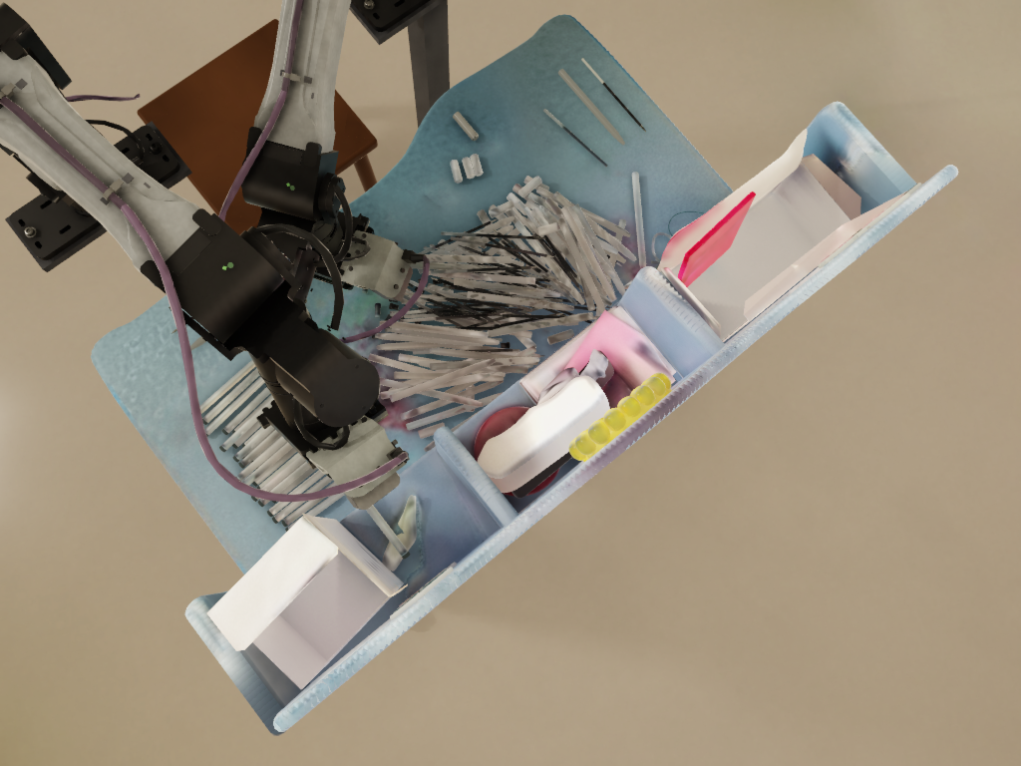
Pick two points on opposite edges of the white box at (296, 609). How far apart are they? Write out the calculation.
Physical size ≈ 13.1 cm
Opposite edges: (259, 649), (360, 543)
Apparent size = √((360 − 259)² + (649 − 543)²) = 146 px
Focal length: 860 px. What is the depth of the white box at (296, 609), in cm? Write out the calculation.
Depth = focal length × physical size ÷ apparent size = 860 × 13.1 ÷ 146 = 77.2 cm
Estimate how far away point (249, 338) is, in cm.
64.7
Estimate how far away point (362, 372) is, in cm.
63.8
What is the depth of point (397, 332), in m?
1.013
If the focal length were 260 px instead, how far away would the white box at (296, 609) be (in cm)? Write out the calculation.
Depth = focal length × physical size ÷ apparent size = 260 × 13.1 ÷ 146 = 23.3 cm
